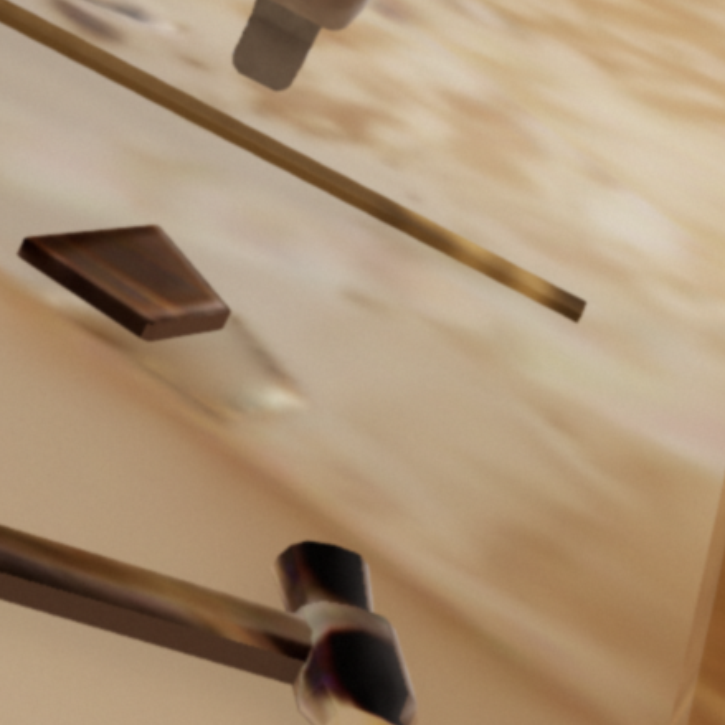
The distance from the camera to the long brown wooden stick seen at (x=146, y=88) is 94.5 cm.
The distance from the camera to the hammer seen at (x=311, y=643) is 73.7 cm.
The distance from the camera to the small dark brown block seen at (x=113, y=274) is 84.3 cm.
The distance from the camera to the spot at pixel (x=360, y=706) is 72.4 cm.
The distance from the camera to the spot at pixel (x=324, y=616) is 74.3 cm.
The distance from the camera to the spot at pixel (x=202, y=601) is 73.1 cm.
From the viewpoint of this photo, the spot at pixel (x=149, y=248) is 86.3 cm away.
